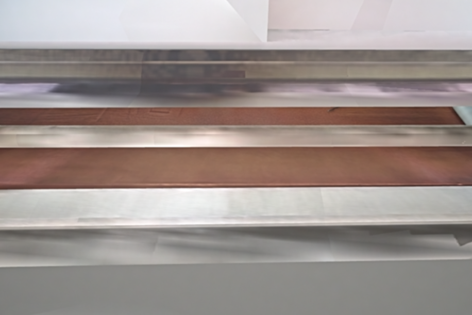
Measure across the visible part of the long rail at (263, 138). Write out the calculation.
True span ≈ 3.5 cm
Edge pixels: (263, 125), (263, 146)
Span in the image = 146 - 125 = 21 px
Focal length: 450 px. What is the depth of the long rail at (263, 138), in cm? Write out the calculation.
Depth = focal length * true span / span in the image = 450 * 3.5 / 21 = 75.0 cm
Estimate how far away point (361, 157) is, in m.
0.935
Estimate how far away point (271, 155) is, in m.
0.929
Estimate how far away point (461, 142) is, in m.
0.749
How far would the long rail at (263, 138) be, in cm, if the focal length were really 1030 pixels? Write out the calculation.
Depth = focal length * true span / span in the image = 1030 * 3.5 / 21 = 171.7 cm
